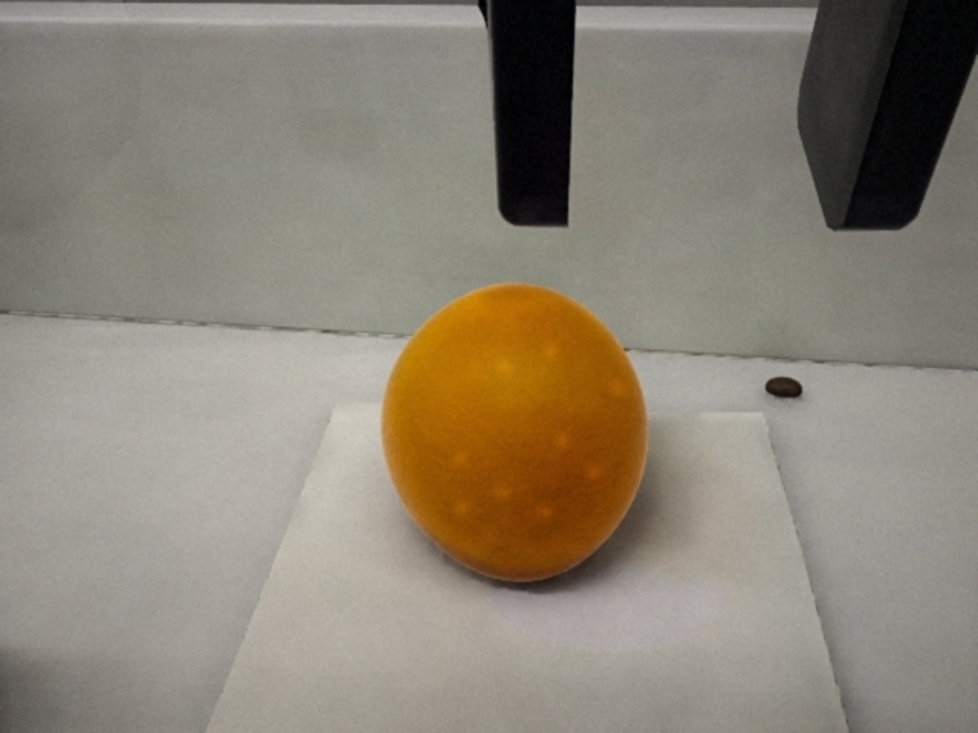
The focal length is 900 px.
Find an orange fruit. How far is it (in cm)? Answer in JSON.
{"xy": [482, 452], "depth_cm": 18.5}
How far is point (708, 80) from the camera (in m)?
0.236
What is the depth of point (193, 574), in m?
0.215
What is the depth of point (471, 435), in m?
0.186
